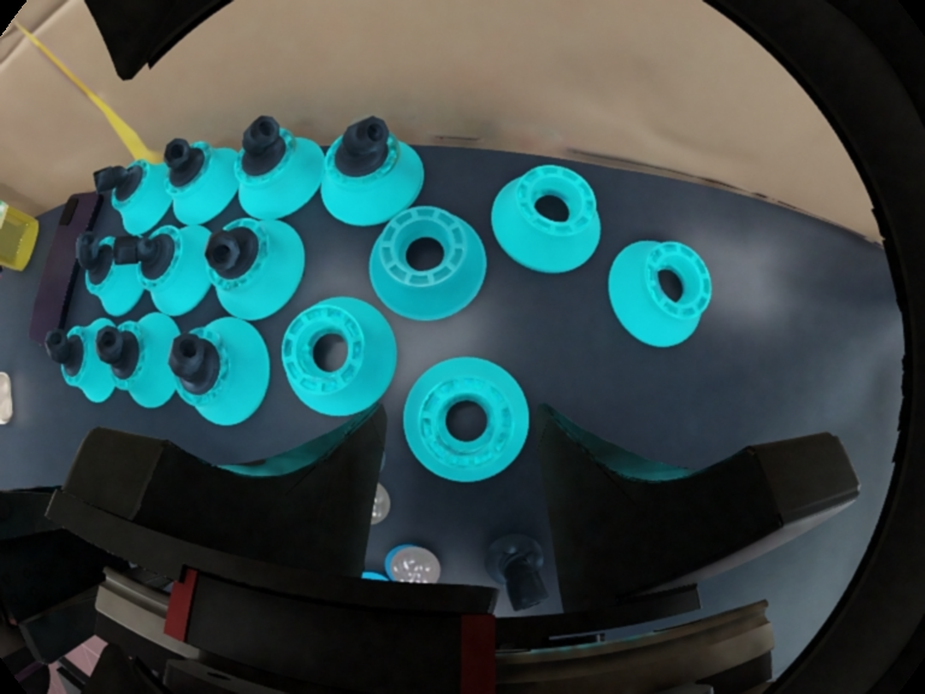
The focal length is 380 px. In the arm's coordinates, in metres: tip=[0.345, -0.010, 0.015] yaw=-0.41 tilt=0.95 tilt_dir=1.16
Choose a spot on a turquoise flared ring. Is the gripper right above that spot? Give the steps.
Turquoise flared ring: at (358, 390)
Spot straight below the gripper: (460, 400)
Offset right in the image ≈ -0.049 m
Offset up in the image ≈ 0.004 m
Image right, in the arm's axes = (cos(yaw), sin(yaw)) = (cos(-0.41), sin(-0.41)) = (0.917, -0.399)
Image up, in the arm's axes = (-sin(yaw), cos(yaw)) = (0.399, 0.917)
Move = offset right × image right + offset up × image up = -0.049 × (0.917, -0.399) + 0.004 × (0.399, 0.917) = (-0.043, 0.023) m
New position = tip + move = (0.345, -0.010) + (-0.043, 0.023) = (0.302, 0.013) m
Distance to move = √((-0.043)² + 0.023²) = 0.049 m
Lined up (within 0.02 m)? 0.049 ≥ 0.02, so no
